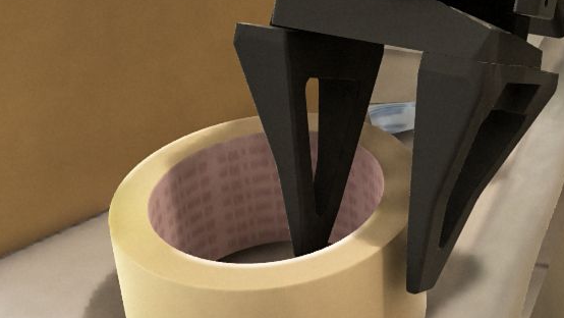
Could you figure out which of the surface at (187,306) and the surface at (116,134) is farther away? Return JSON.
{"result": "surface at (116,134)"}
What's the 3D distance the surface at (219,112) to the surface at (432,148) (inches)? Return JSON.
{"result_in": 7.3}
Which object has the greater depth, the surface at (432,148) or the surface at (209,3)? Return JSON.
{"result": "surface at (209,3)"}
